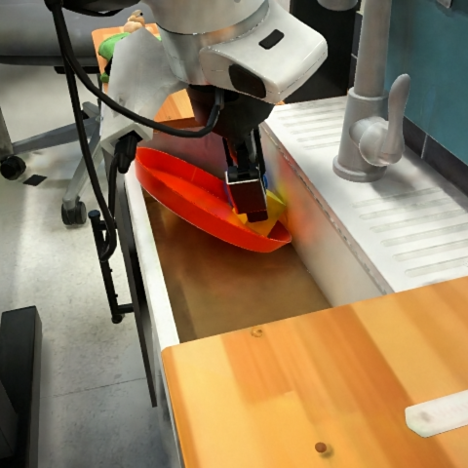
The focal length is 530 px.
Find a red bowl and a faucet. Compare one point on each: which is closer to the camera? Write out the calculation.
Red bowl: at (155, 172), depth ≈ 57.3 cm
Faucet: at (367, 81), depth ≈ 43.6 cm
Depths: 43.6 < 57.3
Closer to the camera: faucet
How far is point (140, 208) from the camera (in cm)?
47.4
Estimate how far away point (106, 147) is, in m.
0.410
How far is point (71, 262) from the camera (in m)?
1.299
